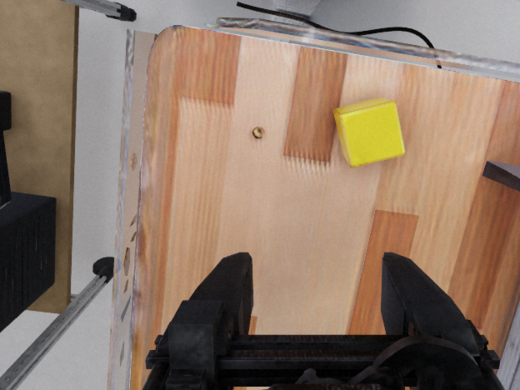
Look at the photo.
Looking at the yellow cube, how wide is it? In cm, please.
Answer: approximately 3.2 centimeters
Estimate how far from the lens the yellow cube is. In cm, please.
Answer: approximately 18.5 centimeters
